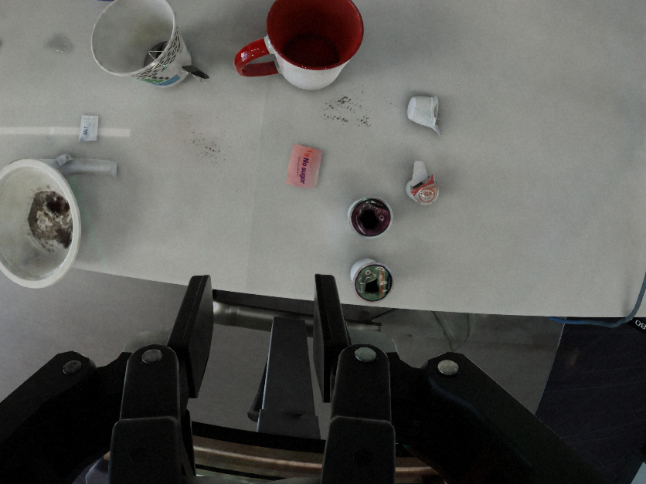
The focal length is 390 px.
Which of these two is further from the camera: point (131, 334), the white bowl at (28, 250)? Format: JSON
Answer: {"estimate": "point (131, 334)"}
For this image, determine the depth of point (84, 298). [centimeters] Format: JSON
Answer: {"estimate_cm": 127.8}
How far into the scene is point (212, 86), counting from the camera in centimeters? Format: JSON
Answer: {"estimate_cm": 41.3}
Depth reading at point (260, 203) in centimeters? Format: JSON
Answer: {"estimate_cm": 43.8}
